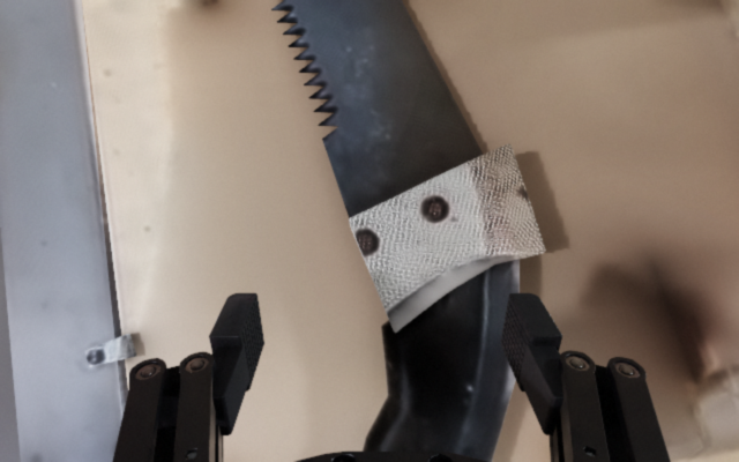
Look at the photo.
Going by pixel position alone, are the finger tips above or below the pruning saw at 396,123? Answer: below
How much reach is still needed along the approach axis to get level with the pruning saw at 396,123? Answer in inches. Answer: 3.8
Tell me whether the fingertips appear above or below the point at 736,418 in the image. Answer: above
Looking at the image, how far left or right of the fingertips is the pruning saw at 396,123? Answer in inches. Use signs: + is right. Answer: 0.3
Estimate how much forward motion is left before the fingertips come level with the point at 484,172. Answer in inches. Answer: 2.6
